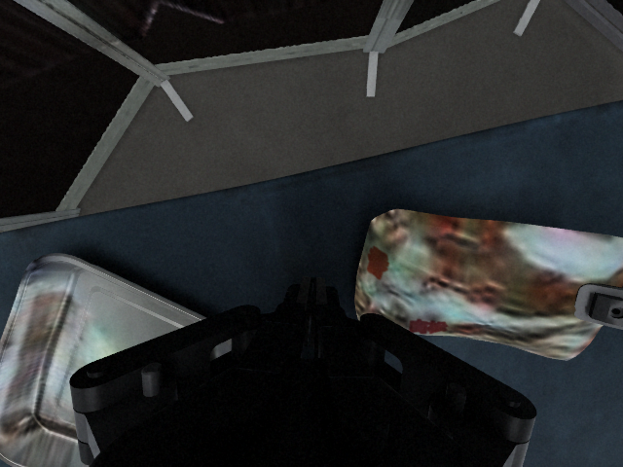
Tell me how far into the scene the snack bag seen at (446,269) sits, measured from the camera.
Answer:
roughly 16.2 centimetres
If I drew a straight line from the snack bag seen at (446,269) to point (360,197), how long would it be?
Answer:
roughly 7.8 centimetres
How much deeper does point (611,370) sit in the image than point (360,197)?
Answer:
roughly 3.0 centimetres
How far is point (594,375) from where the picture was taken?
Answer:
roughly 23.1 centimetres
